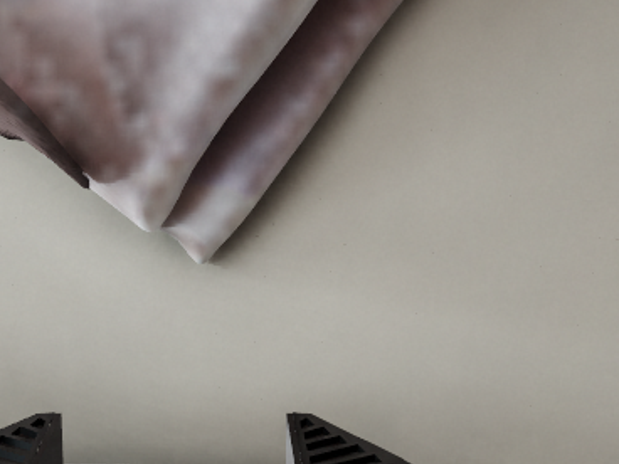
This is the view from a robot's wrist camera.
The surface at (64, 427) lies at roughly 33 centimetres from the camera.
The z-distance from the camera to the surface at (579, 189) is 31 centimetres.
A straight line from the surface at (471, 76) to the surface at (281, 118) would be 5 centimetres long.
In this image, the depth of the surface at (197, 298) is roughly 33 centimetres.
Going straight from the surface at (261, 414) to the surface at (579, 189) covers 11 centimetres.
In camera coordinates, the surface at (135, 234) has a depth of 34 centimetres.
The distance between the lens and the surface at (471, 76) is 32 centimetres.
